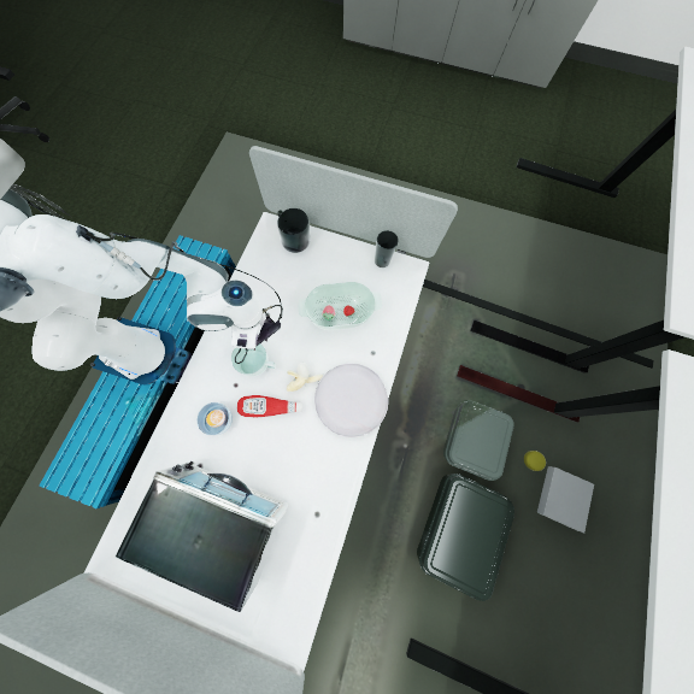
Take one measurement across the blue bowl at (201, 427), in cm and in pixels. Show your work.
Real span ~ 12.9 cm
Edge pixels: (196, 418), (232, 418)
Span in pixels = 232 - 196 = 36 px
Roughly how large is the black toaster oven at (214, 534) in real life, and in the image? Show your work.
Real span ~ 38.6 cm
Edge pixels: (141, 502), (267, 558)
Span in pixels = sqrt((267 - 141)**2 + (558 - 502)**2) = 138 px
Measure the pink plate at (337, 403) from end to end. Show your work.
Real span ~ 27.0 cm
Edge pixels: (325, 426), (377, 374)
Span in pixels = sqrt((377 - 325)**2 + (426 - 374)**2) = 74 px
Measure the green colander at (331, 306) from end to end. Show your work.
Real span ~ 30.8 cm
Edge pixels: (299, 310), (381, 302)
Span in pixels = sqrt((381 - 299)**2 + (310 - 302)**2) = 82 px
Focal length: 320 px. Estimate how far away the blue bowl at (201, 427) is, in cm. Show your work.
Distance from the camera = focal length * real span / span in pixels = 320 * 12.9 / 36 = 114.7 cm
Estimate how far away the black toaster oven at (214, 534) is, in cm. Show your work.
Distance from the camera = focal length * real span / span in pixels = 320 * 38.6 / 138 = 89.5 cm
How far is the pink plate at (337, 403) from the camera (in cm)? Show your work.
Distance from the camera = focal length * real span / span in pixels = 320 * 27.0 / 74 = 116.8 cm
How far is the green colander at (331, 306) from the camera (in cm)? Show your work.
Distance from the camera = focal length * real span / span in pixels = 320 * 30.8 / 82 = 120.2 cm
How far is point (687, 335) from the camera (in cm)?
111.8
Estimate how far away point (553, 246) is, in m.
2.04
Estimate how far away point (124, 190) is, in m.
2.14
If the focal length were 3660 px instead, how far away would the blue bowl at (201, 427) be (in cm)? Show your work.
Distance from the camera = focal length * real span / span in pixels = 3660 * 12.9 / 36 = 1311.5 cm
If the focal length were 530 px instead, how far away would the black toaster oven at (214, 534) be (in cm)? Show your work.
Distance from the camera = focal length * real span / span in pixels = 530 * 38.6 / 138 = 148.2 cm
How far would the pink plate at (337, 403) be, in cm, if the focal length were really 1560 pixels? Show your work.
Distance from the camera = focal length * real span / span in pixels = 1560 * 27.0 / 74 = 569.2 cm
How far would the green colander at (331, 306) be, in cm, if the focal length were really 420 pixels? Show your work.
Distance from the camera = focal length * real span / span in pixels = 420 * 30.8 / 82 = 157.8 cm
